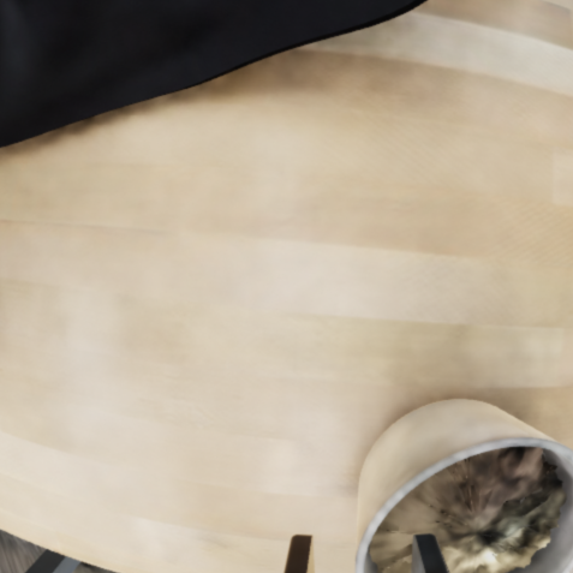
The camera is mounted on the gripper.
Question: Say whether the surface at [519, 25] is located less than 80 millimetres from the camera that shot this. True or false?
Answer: False

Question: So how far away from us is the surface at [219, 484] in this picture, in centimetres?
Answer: 16.7 centimetres

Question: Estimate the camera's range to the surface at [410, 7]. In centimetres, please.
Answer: 7.2 centimetres

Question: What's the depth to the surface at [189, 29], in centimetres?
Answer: 11.7 centimetres

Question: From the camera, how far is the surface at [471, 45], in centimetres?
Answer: 14.7 centimetres

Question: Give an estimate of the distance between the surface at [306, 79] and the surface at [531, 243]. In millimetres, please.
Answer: 114 millimetres

